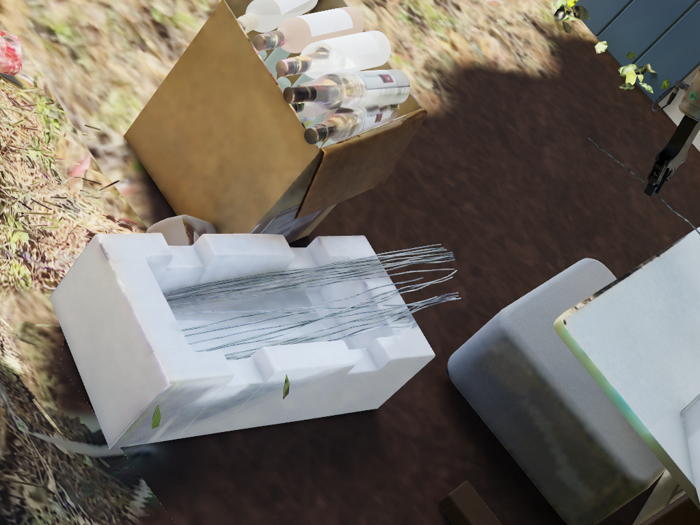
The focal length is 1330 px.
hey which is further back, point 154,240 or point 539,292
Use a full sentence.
Of point 154,240 and point 539,292, the more distant from the viewpoint is point 539,292.

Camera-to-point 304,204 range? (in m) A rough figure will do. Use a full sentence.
From the viewpoint of this photo, point 304,204 is 2.6 metres away.

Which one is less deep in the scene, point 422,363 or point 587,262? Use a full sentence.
Between point 587,262 and point 422,363, the nearer to the camera turns out to be point 422,363.

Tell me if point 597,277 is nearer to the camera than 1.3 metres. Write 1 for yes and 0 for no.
0

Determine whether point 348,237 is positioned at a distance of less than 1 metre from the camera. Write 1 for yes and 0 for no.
0

